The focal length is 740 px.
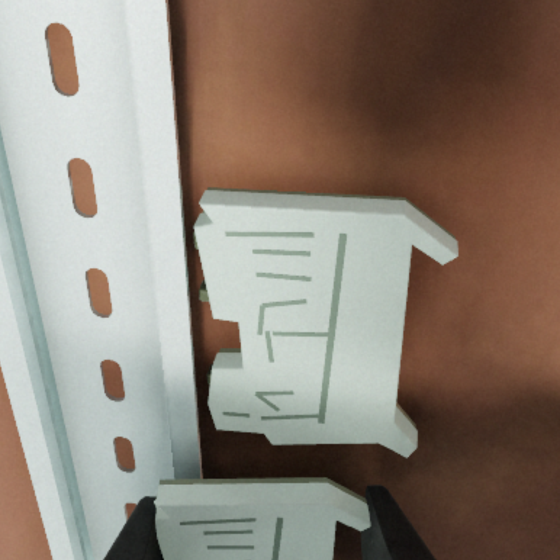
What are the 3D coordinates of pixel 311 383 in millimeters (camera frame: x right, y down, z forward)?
(5, 17, 120)

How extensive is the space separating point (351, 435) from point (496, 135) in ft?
0.179

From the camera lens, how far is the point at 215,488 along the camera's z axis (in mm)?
125

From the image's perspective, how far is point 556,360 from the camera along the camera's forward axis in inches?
4.66

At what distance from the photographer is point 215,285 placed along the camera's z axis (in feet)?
0.367

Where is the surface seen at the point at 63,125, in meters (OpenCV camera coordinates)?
(-0.032, -0.022, 0.107)

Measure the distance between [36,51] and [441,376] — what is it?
80 millimetres

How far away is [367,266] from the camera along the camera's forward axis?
106 mm

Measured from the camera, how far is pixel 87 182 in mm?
113

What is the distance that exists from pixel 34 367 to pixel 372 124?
0.073 m

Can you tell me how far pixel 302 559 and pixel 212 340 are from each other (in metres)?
0.042

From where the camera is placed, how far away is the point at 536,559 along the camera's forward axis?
0.146 meters

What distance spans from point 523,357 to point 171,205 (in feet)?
0.197

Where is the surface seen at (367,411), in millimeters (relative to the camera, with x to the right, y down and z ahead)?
(14, 21, 122)

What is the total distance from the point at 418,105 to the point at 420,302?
1.26 inches

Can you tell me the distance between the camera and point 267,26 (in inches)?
3.77

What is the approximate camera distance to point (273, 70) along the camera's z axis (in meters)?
0.099

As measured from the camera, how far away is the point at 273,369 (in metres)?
0.120
